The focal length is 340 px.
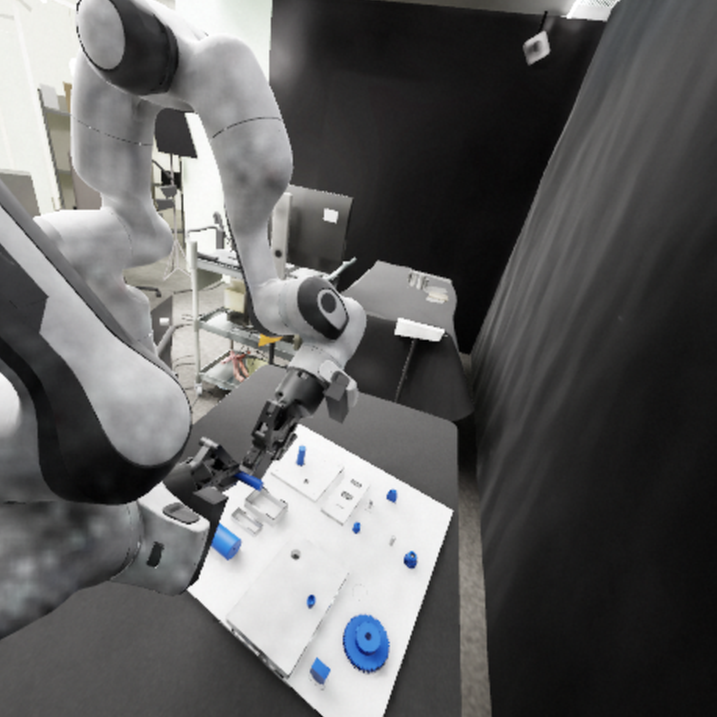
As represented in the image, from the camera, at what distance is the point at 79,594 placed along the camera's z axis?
1.417 ft

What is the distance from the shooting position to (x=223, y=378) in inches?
79.20

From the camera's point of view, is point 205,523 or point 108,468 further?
point 205,523

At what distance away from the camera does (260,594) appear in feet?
1.520

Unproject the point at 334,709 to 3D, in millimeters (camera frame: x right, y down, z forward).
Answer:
(-29, 409, 390)

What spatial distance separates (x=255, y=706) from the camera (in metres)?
0.382

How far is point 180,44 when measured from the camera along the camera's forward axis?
1.340ft

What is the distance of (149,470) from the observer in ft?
0.673

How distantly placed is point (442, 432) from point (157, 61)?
2.889 feet

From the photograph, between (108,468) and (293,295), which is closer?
(108,468)

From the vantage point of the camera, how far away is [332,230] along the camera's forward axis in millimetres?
1476

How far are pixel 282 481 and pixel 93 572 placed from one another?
41.1 centimetres

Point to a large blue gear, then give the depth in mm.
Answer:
(370, 637), 449 mm

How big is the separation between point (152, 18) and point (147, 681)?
30.29 inches

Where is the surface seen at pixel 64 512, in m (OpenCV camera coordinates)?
(-0.212, 0.111, 0.234)

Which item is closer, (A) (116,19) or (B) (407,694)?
(A) (116,19)

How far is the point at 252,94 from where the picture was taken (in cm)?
42.8

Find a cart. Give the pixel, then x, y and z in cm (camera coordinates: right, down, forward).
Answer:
(232,368), at (-80.8, 6.3, 211.8)

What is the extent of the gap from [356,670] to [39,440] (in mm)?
464
